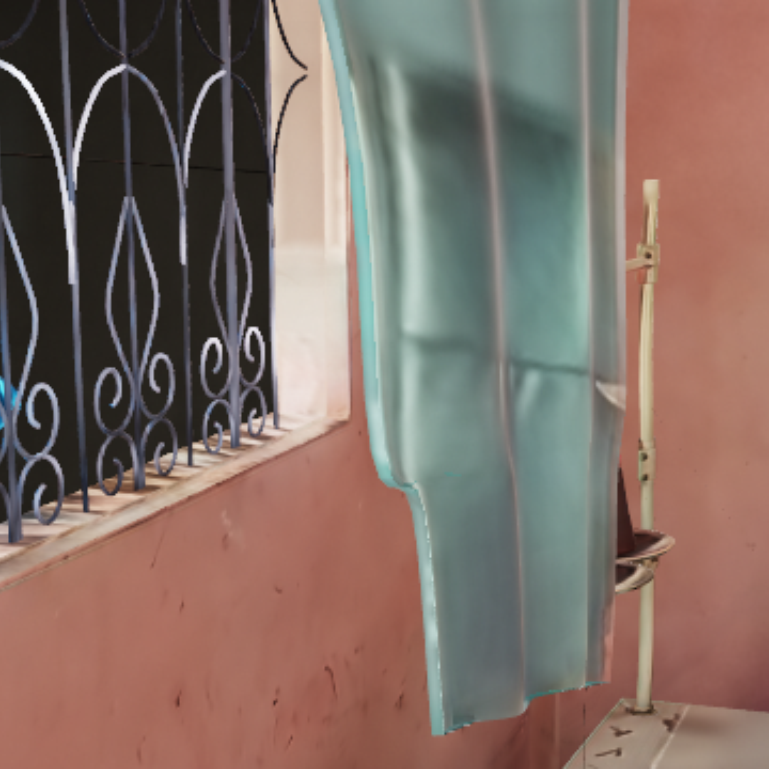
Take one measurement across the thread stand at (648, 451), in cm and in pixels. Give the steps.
Real span ≈ 62.7 cm
Edge pixels: (639, 715), (657, 196)
Apparent span = √((657 - 639)² + (715 - 196)²) = 519 px
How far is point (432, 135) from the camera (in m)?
0.699
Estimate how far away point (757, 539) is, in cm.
237.4
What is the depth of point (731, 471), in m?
2.368
